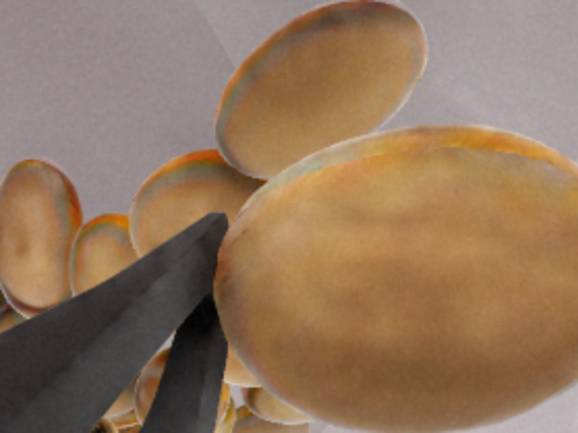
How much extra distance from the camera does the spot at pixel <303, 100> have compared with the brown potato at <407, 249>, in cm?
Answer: The camera's distance to the spot at pixel <303, 100> is greater than its distance to the brown potato at <407, 249> by 10.6cm.
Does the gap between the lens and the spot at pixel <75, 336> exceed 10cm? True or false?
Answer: False.
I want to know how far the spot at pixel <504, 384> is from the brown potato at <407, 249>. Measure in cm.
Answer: The actual distance between the spot at pixel <504, 384> and the brown potato at <407, 249> is close to 2.5cm.
